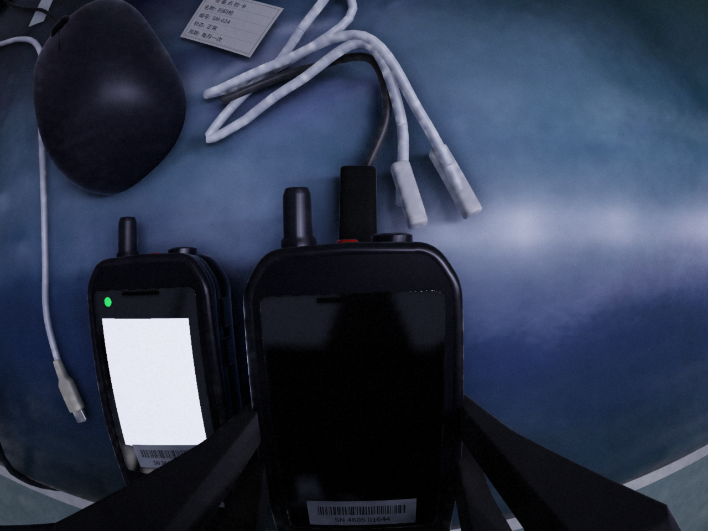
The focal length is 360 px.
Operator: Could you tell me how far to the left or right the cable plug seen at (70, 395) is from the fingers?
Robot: 142 mm to the left
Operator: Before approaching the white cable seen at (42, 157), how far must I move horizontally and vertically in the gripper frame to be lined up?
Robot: 164 mm to the left and 82 mm up
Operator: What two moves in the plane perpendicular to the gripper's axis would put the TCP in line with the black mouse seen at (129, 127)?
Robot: 87 mm to the left and 87 mm up
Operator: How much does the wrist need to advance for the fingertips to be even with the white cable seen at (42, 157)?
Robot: roughly 66 mm
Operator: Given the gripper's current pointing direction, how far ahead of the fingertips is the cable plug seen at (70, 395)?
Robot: roughly 18 mm
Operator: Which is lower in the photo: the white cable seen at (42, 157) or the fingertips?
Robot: the fingertips
